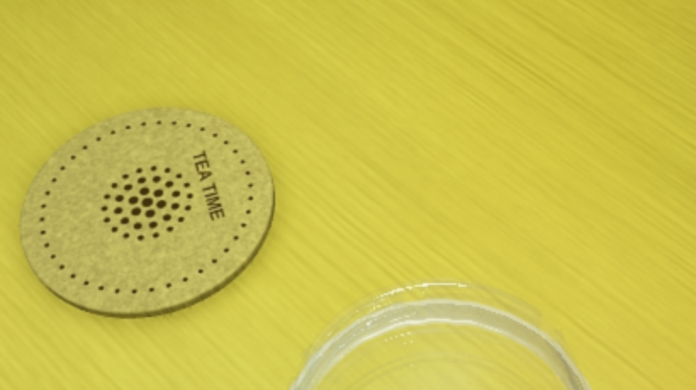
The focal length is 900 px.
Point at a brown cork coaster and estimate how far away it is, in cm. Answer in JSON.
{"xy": [187, 190], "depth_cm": 34.2}
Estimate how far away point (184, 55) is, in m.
0.384
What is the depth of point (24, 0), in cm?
40.1
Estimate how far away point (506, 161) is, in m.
0.355
